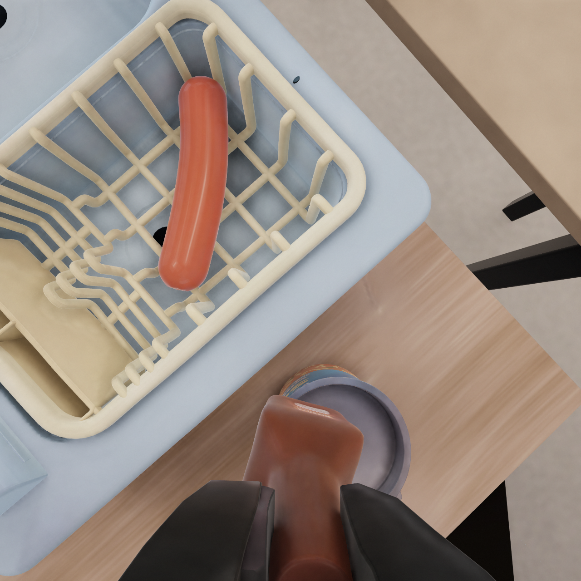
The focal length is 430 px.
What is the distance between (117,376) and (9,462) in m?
0.057

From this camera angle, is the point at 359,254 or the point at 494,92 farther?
the point at 494,92

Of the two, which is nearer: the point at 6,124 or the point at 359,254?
the point at 359,254

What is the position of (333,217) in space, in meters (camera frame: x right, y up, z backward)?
(0.019, 0.033, -0.194)

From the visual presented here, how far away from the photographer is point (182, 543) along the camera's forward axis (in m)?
0.064

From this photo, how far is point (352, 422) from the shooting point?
0.208 m

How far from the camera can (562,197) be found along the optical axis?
0.319m

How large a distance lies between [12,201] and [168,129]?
0.298 feet

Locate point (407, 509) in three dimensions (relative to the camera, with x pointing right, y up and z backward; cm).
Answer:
(2.3, -4.2, -8.3)

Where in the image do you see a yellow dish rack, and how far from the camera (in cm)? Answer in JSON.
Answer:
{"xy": [91, 361], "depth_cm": 20.6}

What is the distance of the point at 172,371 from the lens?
191 millimetres

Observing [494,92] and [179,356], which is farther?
[494,92]

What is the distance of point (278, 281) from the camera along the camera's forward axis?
0.657 ft

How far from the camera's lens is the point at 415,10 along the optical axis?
1.075ft

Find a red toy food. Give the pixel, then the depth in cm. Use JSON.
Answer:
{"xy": [207, 178], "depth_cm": 22.4}

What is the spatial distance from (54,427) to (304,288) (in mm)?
125

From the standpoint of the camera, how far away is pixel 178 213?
0.730 ft

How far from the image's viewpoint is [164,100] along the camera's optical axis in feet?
0.799

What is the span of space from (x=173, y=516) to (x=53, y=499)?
0.160 metres
